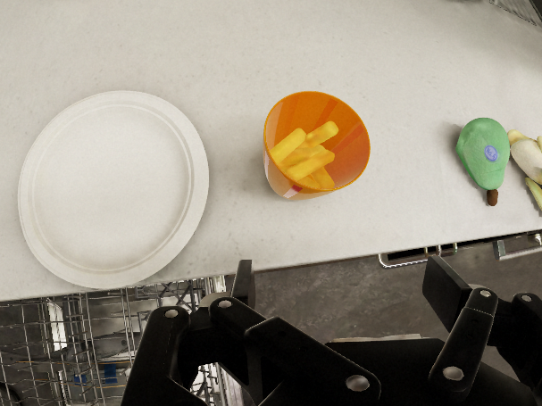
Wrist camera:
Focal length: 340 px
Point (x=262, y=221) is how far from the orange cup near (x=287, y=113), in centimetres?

9.4 centimetres

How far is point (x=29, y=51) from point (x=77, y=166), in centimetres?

18.3 centimetres

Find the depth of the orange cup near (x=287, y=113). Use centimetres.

25.7 centimetres

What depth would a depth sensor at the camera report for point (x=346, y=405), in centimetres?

6.4 centimetres

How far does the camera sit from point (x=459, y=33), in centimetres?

41.2 centimetres

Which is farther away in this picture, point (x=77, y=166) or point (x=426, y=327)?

Point (x=426, y=327)

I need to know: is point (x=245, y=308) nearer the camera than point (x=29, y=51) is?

Yep

